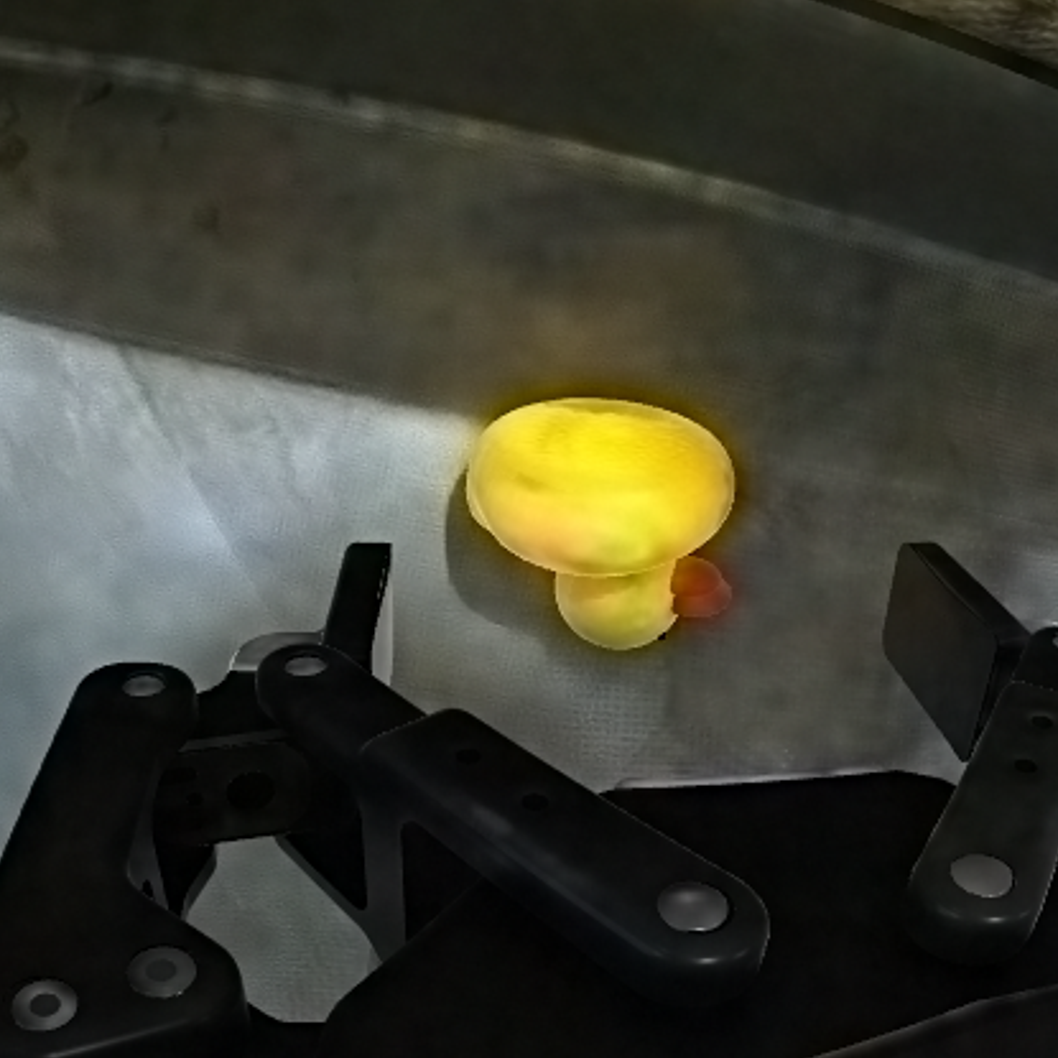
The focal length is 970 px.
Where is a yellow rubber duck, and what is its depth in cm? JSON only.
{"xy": [610, 460], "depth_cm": 24.2}
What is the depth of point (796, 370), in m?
0.29
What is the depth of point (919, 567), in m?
0.15
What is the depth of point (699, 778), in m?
0.09
